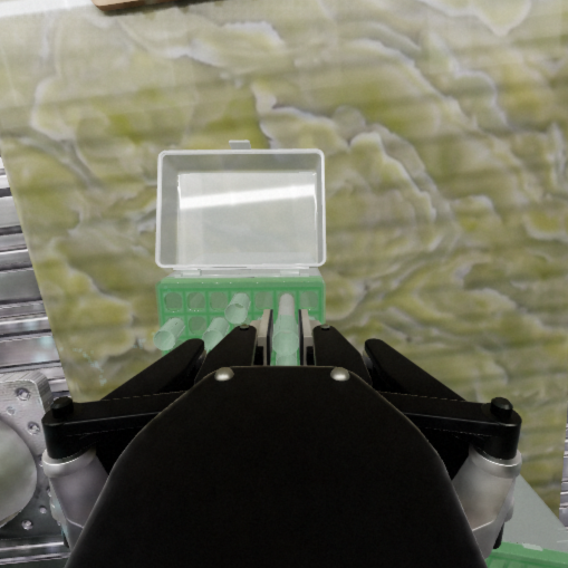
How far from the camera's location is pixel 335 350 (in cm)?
13.0

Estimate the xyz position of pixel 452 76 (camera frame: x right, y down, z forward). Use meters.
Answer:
(0.168, -0.207, 0.319)

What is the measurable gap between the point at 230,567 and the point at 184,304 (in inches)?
8.36

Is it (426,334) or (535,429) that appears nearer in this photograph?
(426,334)

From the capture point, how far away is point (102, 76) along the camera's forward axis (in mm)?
324

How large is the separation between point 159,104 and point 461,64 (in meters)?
0.304

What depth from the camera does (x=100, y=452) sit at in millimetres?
100

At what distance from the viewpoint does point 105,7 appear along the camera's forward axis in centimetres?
30.2

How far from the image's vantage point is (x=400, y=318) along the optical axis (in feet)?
1.279

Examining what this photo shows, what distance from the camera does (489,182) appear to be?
1.138 ft

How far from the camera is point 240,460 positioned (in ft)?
0.216

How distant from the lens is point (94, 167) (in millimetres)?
348

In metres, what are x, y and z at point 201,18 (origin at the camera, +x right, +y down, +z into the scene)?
(-0.079, -0.256, 0.309)

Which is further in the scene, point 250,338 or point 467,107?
point 467,107

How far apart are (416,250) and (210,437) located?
34.5 centimetres

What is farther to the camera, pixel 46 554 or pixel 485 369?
pixel 46 554

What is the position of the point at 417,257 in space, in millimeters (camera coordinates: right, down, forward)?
(149, -31, 370)

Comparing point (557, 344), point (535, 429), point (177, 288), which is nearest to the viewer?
point (177, 288)

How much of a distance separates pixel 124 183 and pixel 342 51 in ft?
0.849

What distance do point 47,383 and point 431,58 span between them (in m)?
0.556

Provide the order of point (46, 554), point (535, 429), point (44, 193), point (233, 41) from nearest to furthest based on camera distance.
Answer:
point (233, 41) < point (44, 193) < point (535, 429) < point (46, 554)

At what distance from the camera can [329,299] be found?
15.14 inches

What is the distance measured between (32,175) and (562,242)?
0.576 m
